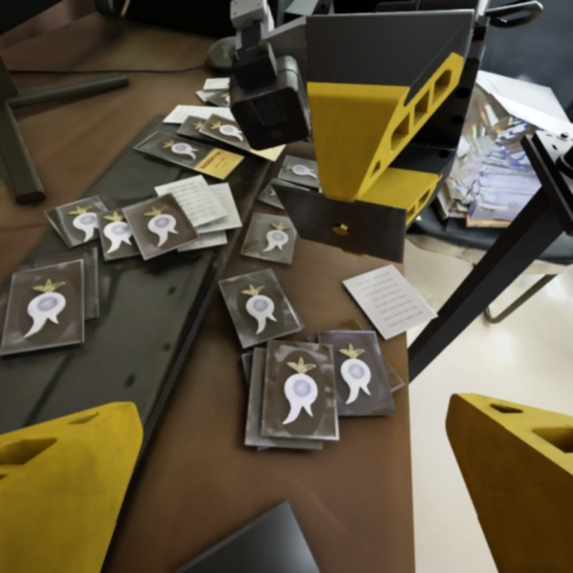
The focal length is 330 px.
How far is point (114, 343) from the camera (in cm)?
19.4
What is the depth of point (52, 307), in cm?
19.4
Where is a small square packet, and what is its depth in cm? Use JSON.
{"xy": [153, 236], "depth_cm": 23.2}
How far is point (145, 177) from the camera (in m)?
0.294
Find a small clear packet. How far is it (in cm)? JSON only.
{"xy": [248, 305], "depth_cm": 22.7}
